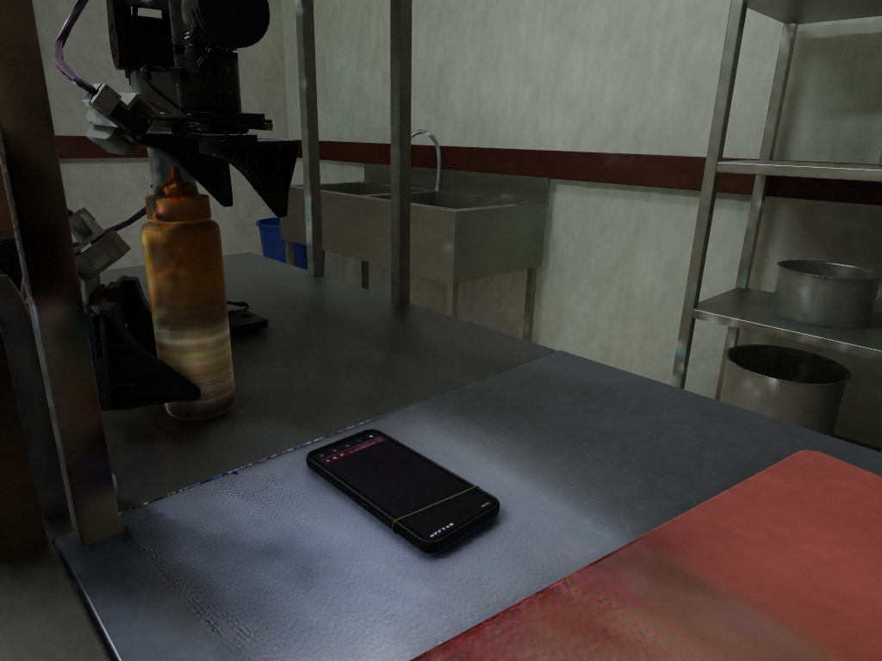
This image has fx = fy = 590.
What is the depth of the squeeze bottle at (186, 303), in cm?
59.0
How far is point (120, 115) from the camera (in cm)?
49.0
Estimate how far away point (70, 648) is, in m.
0.318
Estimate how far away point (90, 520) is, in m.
0.416
